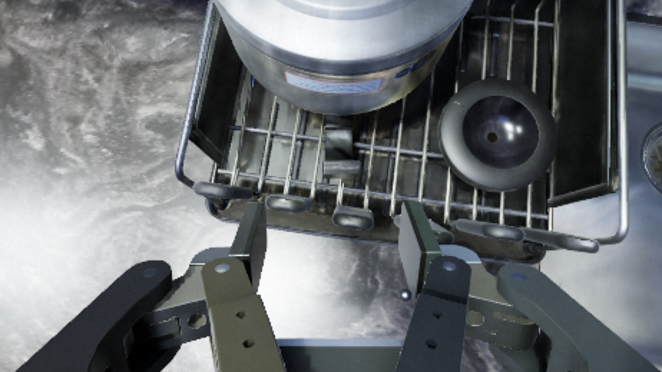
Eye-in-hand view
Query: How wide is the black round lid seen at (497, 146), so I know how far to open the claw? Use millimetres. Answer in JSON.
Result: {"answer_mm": 90}
